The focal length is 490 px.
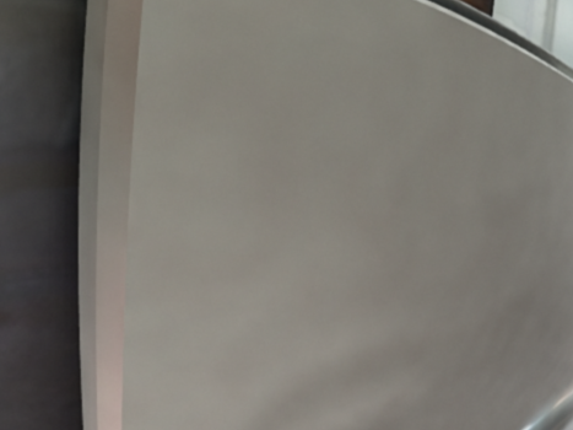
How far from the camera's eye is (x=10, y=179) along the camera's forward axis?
63 millimetres

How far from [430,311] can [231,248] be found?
52 mm

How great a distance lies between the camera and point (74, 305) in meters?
0.075

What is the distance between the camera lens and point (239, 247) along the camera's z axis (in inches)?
2.57

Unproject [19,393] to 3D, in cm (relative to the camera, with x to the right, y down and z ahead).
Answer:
(-4.8, 3.1, 7.4)

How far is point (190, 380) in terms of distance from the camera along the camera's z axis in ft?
0.223

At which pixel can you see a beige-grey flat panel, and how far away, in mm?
(360,340), 88 mm

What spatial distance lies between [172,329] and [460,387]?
0.303 feet

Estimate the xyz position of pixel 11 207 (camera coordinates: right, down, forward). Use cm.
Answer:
(-4.0, -0.3, 6.4)

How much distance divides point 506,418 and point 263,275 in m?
0.140

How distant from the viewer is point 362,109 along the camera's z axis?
7.0 cm

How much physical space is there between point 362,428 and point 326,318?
38mm

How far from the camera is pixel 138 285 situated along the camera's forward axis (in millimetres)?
58

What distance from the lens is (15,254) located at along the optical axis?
6.6cm

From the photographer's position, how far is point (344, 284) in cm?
8.0
